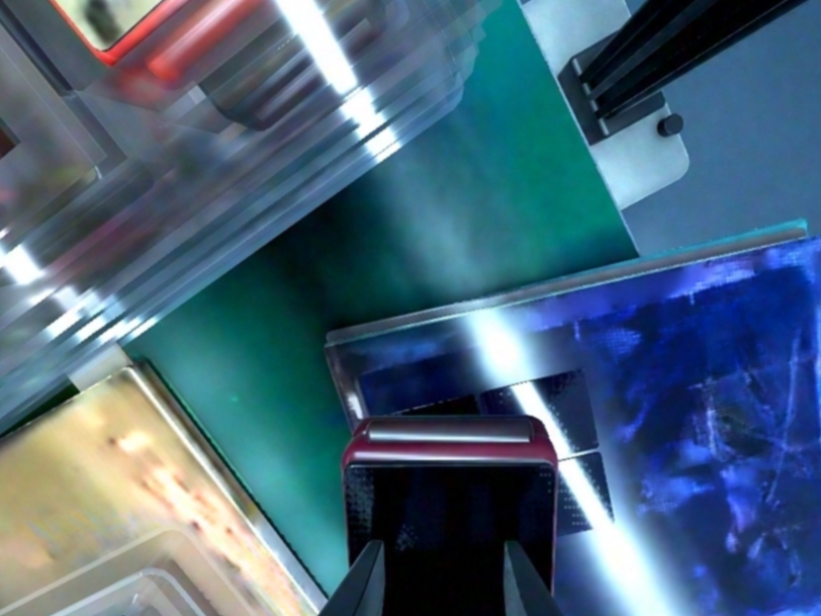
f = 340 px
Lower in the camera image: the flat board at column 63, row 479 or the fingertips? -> the fingertips
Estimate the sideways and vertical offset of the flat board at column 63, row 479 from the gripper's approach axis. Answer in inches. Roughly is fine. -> left 9 in, down 3 in
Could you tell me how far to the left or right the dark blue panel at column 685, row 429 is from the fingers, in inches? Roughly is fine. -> right 5 in
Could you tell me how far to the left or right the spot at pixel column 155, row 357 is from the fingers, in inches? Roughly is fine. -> left 7 in
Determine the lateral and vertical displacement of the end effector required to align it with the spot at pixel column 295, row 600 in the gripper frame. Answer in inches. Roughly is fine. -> left 4 in, down 6 in
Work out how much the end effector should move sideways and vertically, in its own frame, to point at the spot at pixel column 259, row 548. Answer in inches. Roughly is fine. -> left 5 in, down 5 in
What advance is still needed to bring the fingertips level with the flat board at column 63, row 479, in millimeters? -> 105 mm
